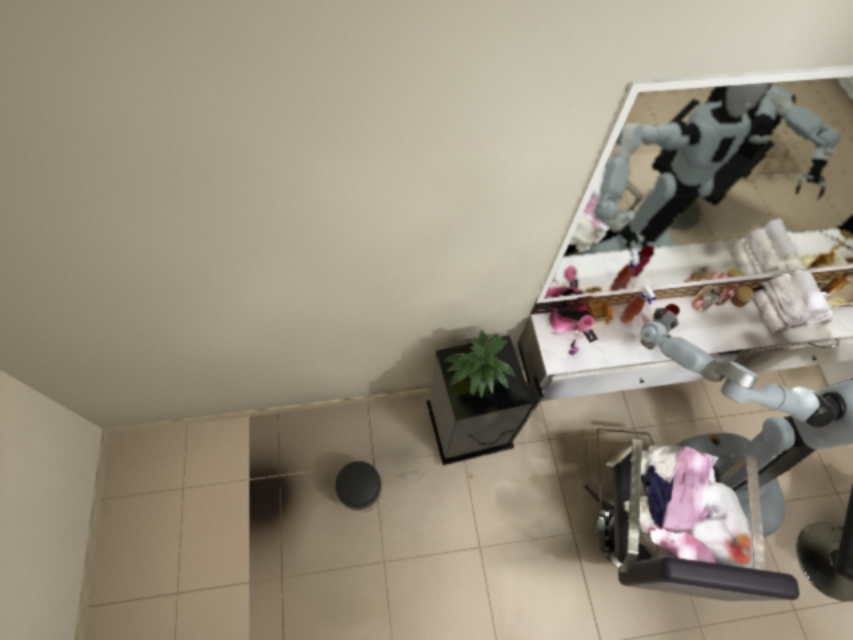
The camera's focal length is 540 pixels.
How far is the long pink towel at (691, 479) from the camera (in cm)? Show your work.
Physical size: about 38.1 cm
Endpoints: (677, 530), (699, 452)
Apparent size = sqrt((699 - 677)^2 + (530 - 452)^2) = 81 px
Depth = focal length * physical size / apparent size = 540 * 38.1 / 81 = 254.0 cm
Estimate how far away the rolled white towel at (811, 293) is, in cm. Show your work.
Physical size: about 20.9 cm
Endpoints: (798, 272), (824, 313)
Apparent size = sqrt((824 - 798)^2 + (313 - 272)^2) = 49 px
Depth = focal length * physical size / apparent size = 540 * 20.9 / 49 = 230.3 cm
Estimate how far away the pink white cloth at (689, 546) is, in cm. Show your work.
Physical size: about 24.9 cm
Endpoints: (651, 539), (711, 550)
Apparent size = sqrt((711 - 651)^2 + (550 - 539)^2) = 61 px
Depth = focal length * physical size / apparent size = 540 * 24.9 / 61 = 220.4 cm
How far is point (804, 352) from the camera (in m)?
2.616
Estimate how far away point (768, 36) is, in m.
1.353
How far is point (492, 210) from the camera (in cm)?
181.0
